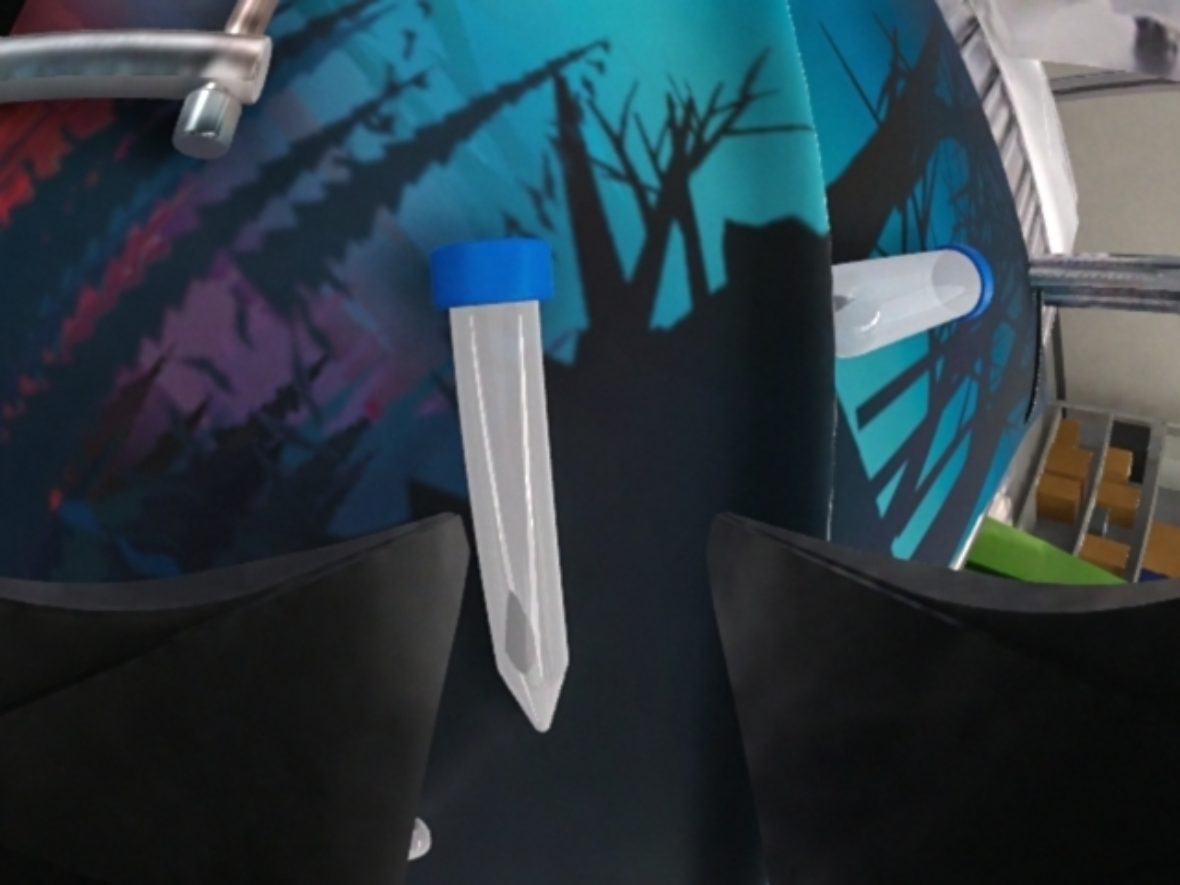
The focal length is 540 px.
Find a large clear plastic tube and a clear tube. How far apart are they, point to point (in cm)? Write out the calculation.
Large clear plastic tube: at (884, 292), depth ~ 13.4 cm
Clear tube: at (515, 563), depth ~ 10.2 cm
Difference in the image plane ~ 11.8 cm
Depth difference = 13.4 - 10.2 = 3.2 cm
Straight-line distance = sqrt(difference in the image plane**2 + depth difference**2) = sqrt(11.8**2 + 3.2**2) = 12.2 cm
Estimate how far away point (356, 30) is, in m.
0.080
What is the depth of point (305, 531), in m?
0.095
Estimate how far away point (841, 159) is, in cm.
15.6
